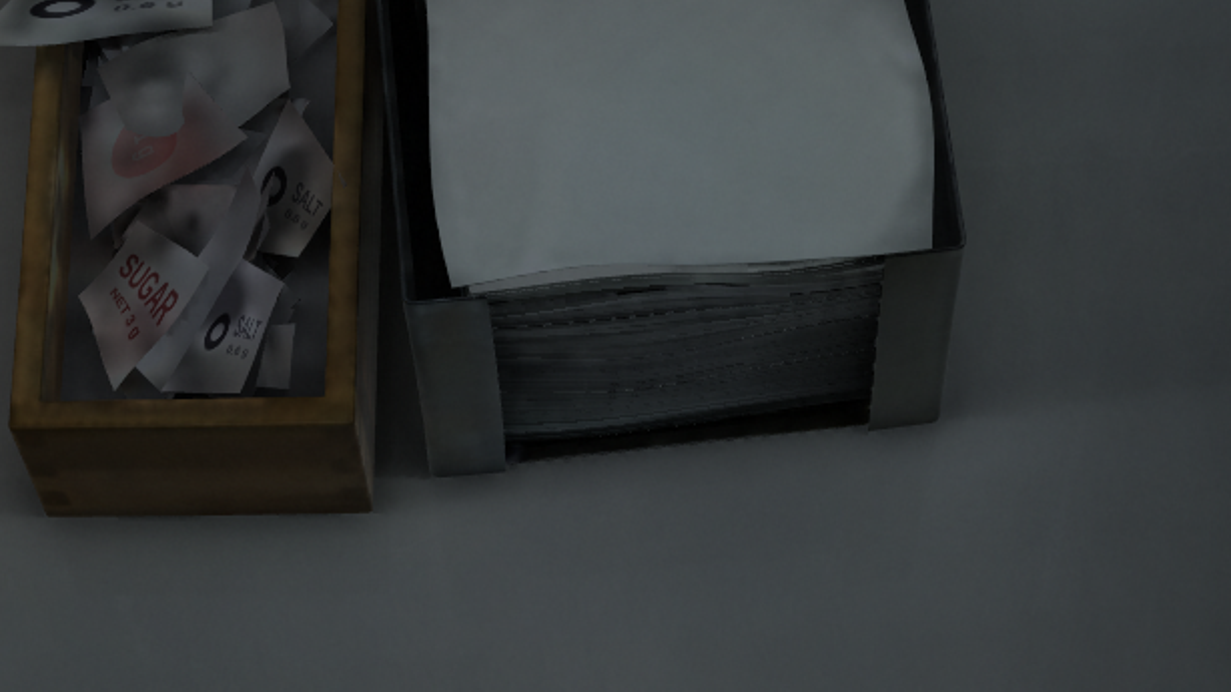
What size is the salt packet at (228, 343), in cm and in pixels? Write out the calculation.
Real size ≈ 3.6 cm
Edges: (199, 392), (270, 274)
Size in the image = √((270 - 199)² + (392 - 274)²) = 138 px
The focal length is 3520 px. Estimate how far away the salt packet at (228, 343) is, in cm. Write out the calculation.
Distance from the camera = focal length × real size / size in the image = 3520 × 3.6 / 138 = 91.8 cm
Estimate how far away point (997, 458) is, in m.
0.960
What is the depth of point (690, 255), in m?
0.876
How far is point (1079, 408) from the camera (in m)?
0.966
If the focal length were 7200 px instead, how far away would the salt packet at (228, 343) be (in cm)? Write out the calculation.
Distance from the camera = focal length × real size / size in the image = 7200 × 3.6 / 138 = 187.8 cm
